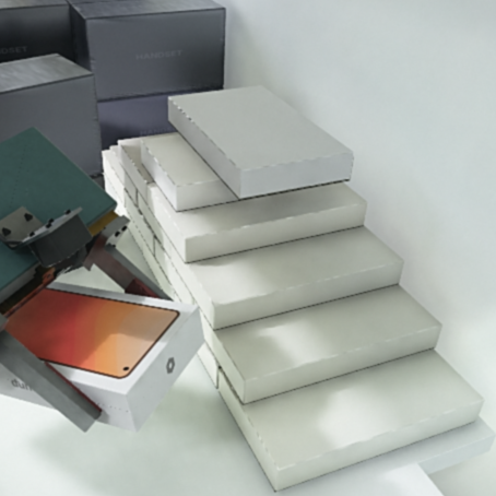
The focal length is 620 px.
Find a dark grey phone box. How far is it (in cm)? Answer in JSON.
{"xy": [158, 55], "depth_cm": 76.5}
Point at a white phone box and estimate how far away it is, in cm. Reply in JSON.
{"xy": [193, 343], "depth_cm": 37.1}
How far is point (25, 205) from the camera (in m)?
0.360
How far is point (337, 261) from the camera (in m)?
0.528
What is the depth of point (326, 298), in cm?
52.0
